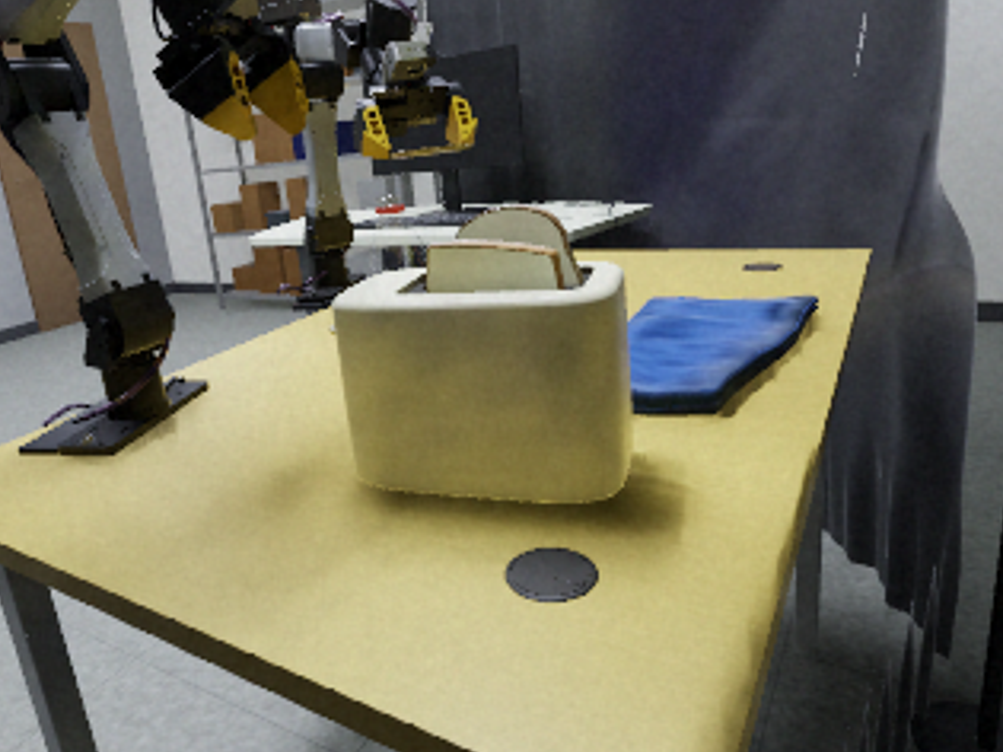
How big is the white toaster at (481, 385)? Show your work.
Real size ≈ 21.7 cm
Edges: (344, 391), (630, 380)
Size in the image = √((630 - 344)² + (391 - 380)²) = 286 px
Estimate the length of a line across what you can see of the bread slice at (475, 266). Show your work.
Real size ≈ 9.8 cm
Edges: (427, 266), (560, 266)
Size in the image = 560 - 427 = 133 px
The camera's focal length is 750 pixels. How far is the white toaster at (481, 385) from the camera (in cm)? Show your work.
Distance = focal length × real size / size in the image = 750 × 21.7 / 286 = 56.9 cm
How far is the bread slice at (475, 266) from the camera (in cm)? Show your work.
Distance = focal length × real size / size in the image = 750 × 9.8 / 133 = 55.3 cm
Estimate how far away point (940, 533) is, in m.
1.34
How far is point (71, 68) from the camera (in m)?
0.80
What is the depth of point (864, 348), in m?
1.48
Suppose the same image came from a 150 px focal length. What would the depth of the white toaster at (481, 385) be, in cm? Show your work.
Distance = focal length × real size / size in the image = 150 × 21.7 / 286 = 11.4 cm
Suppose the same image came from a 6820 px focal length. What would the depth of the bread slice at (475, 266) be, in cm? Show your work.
Distance = focal length × real size / size in the image = 6820 × 9.8 / 133 = 502.5 cm
